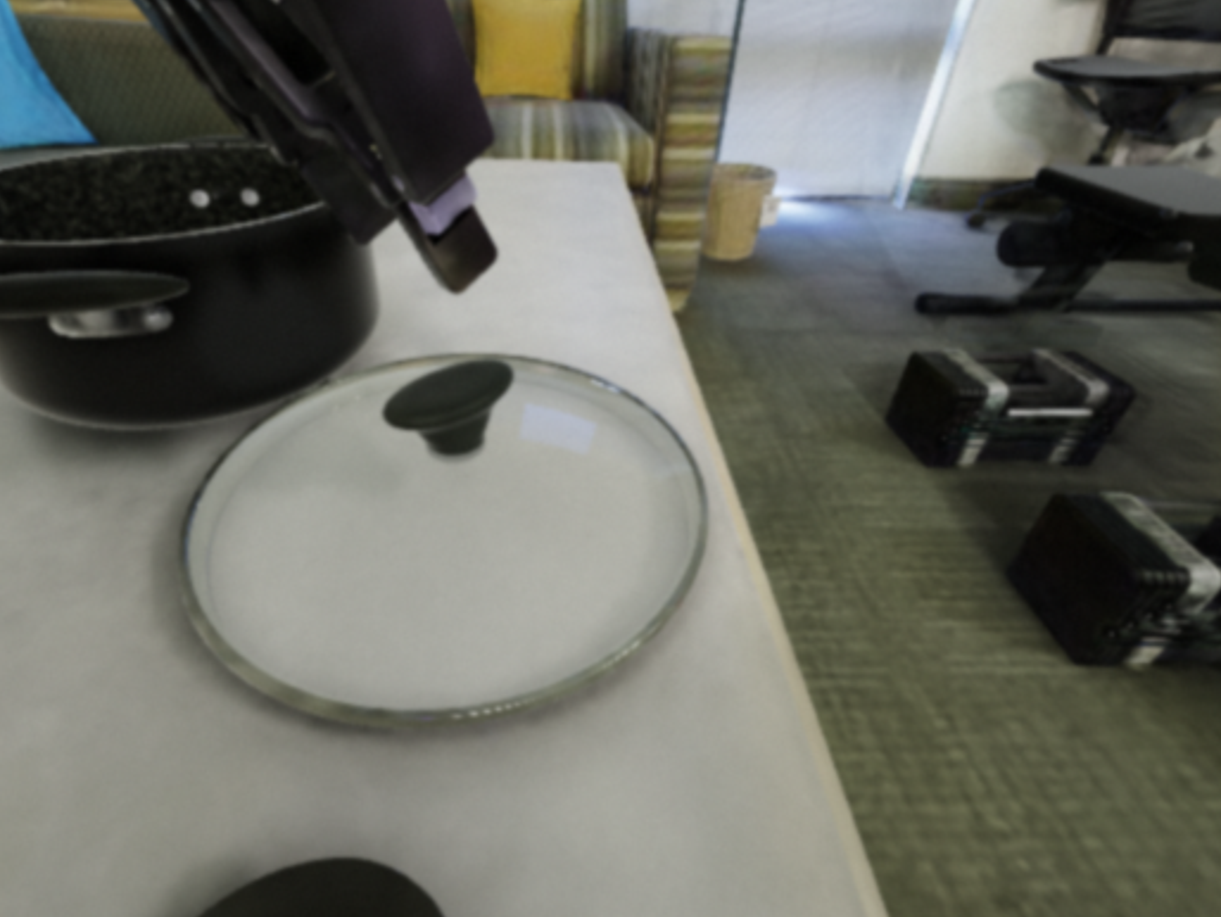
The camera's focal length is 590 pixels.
real width of the dumbbell at (939, 405): 7.5 in
Euclidean distance the clear glass pot lid at (357, 545) to the dumbbell at (939, 405): 41.0 in
proximity winner the clear glass pot lid vs the dumbbell at (939, 405): the clear glass pot lid
the yellow cushion at (511, 39) depth from viewpoint: 57.8 in
